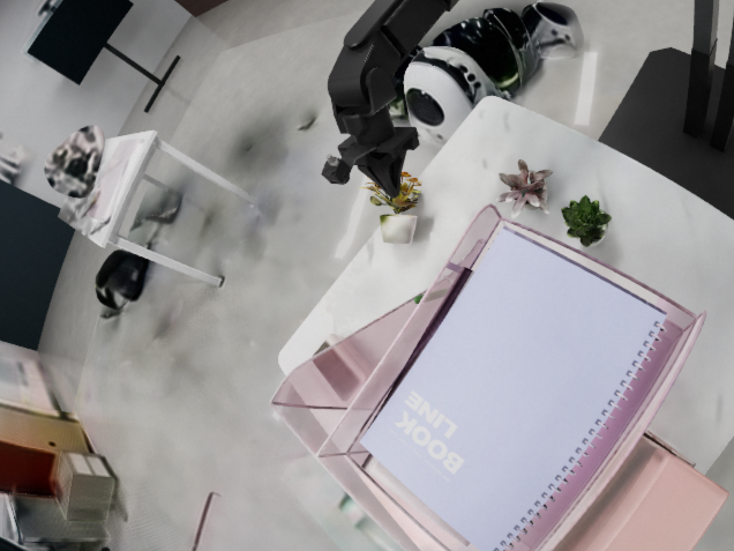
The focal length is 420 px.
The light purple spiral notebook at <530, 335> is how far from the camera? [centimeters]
That's 34.5 centimetres.

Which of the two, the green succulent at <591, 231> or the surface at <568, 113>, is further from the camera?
Looks like the surface at <568, 113>.

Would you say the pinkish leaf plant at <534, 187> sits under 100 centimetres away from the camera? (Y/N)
Y

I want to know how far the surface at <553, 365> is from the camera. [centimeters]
The camera is 32.6 centimetres from the surface at <553, 365>.

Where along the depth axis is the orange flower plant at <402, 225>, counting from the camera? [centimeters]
Somewhere near 70.2 centimetres.

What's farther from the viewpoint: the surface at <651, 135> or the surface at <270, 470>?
That would be the surface at <270, 470>.

